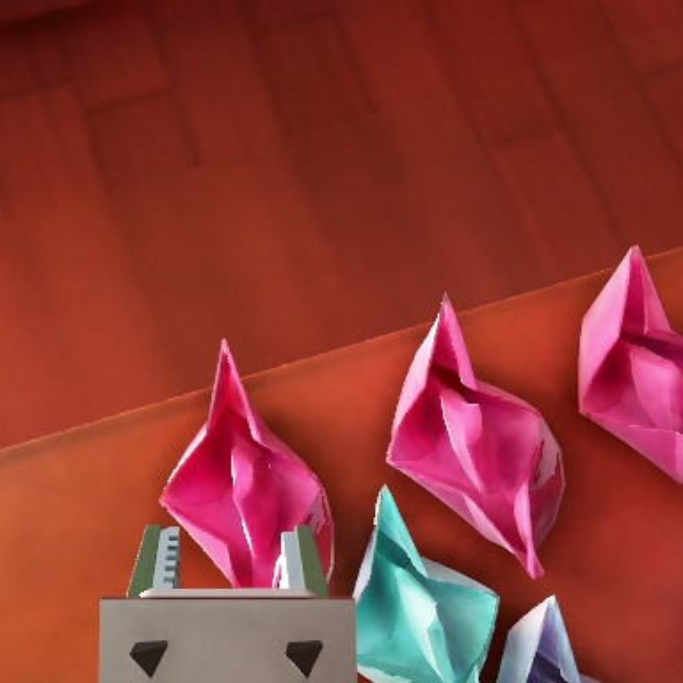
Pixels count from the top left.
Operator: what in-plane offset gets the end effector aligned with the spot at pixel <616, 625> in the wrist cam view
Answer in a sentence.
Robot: In the plane at right angles to the fingers, the tool must move to align with the spot at pixel <616, 625> by 109mm to the right and 41mm down.
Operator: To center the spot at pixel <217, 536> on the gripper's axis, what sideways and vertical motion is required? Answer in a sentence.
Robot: The alignment correction needed for the spot at pixel <217, 536> in the gripper frame is 3mm to the left and 14mm down.
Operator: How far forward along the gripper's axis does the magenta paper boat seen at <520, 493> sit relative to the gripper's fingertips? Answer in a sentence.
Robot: The remaining forward travel before the fingers are even with the magenta paper boat seen at <520, 493> is 45mm.
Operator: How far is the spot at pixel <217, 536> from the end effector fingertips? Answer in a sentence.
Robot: Measured from the fingertips, the spot at pixel <217, 536> is 44mm away.
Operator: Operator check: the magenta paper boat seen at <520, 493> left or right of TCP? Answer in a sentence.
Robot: To grasp the magenta paper boat seen at <520, 493>, the jaws have to slide right.
